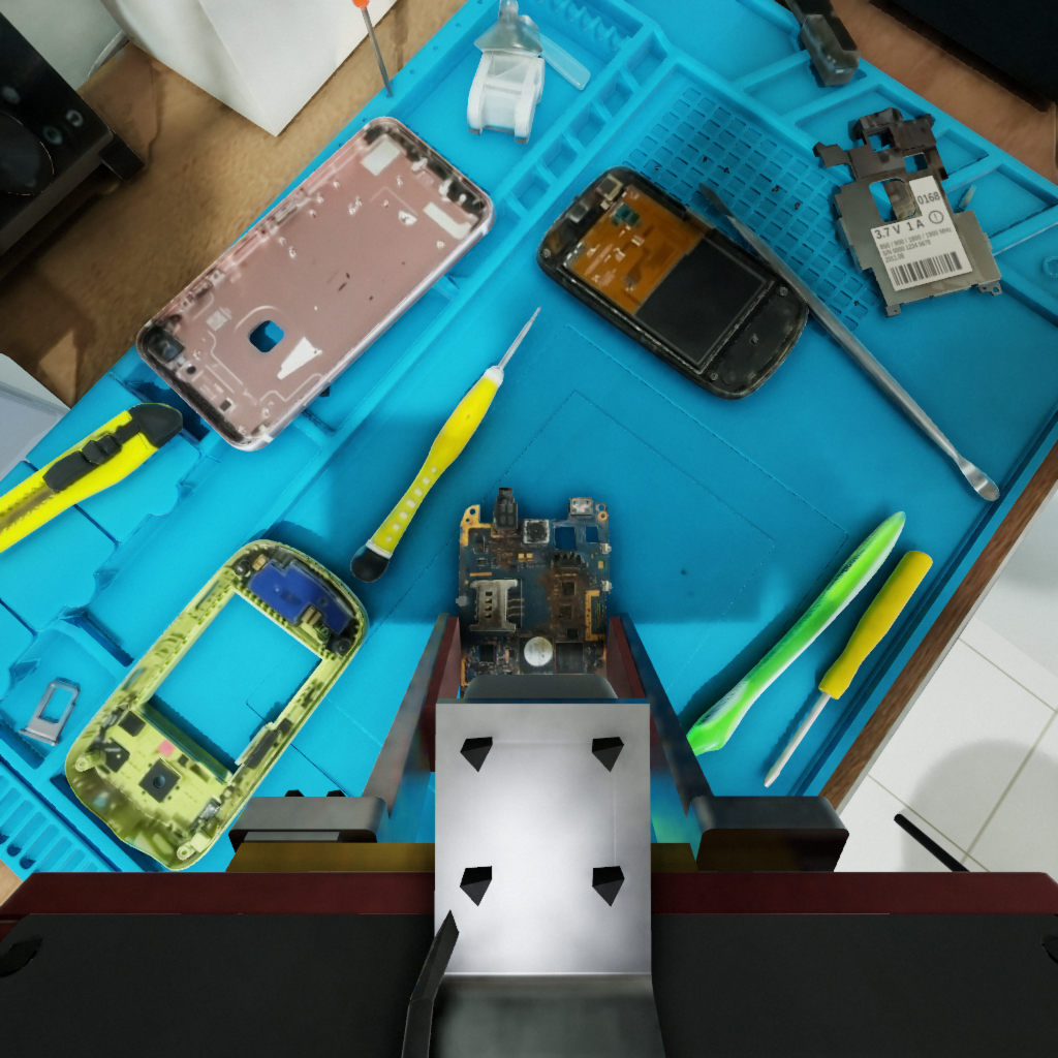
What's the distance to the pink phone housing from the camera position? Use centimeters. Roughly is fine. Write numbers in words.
Eighteen centimetres

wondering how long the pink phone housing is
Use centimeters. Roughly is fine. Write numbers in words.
Fourteen centimetres

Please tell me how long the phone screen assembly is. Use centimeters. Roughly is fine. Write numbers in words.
Eleven centimetres

